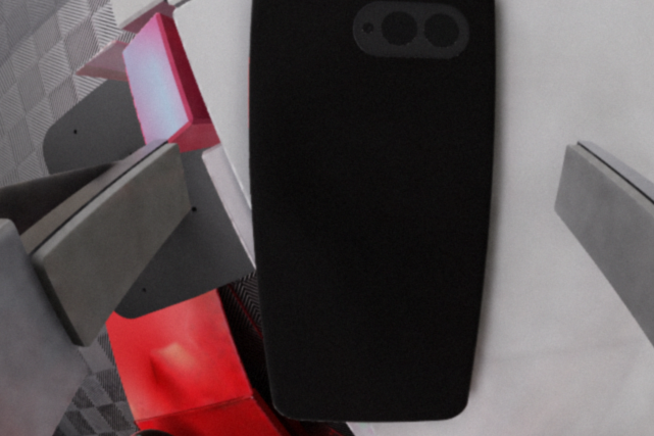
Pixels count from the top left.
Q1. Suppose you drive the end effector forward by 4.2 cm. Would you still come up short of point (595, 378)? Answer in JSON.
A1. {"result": false}

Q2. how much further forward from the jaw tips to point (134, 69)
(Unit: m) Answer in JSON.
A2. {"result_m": 0.052}

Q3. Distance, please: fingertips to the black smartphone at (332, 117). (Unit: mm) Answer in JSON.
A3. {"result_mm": 38}

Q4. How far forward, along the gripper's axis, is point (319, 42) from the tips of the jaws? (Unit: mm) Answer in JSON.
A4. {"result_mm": 42}

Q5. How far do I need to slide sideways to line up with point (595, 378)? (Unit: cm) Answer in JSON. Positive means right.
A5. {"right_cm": 10.3}

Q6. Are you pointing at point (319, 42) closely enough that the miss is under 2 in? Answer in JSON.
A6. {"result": true}

